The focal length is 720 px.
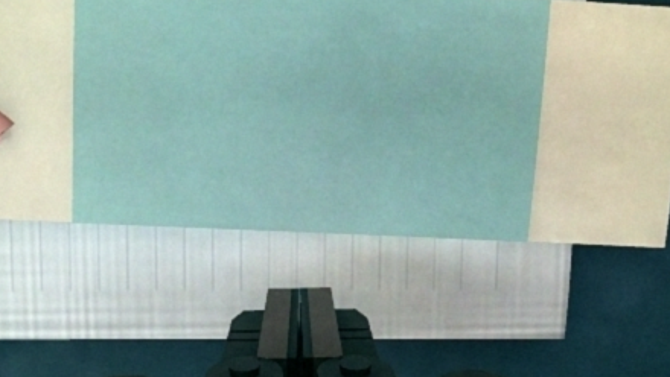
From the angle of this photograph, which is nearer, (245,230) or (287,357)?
(287,357)

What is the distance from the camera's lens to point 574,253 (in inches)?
8.59

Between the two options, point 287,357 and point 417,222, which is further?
point 417,222

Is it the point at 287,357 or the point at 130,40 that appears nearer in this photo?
the point at 287,357

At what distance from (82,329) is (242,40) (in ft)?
0.307

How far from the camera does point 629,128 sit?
20.8 centimetres

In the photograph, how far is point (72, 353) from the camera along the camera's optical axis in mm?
208

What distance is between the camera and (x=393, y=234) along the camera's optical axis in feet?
0.681

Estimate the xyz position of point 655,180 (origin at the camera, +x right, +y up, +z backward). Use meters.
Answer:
(0.092, 0.002, -0.211)

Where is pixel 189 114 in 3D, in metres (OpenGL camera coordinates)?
(-0.040, 0.020, -0.197)

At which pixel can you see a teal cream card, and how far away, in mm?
(72, 69), 193 mm

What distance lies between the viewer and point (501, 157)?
0.679ft

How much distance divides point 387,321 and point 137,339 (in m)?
0.073

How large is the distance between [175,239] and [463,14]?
4.02 inches

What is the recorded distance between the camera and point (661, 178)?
0.211 metres

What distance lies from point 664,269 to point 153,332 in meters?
0.154

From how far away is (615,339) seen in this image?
22.1cm

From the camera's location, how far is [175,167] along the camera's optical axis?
19.9 centimetres
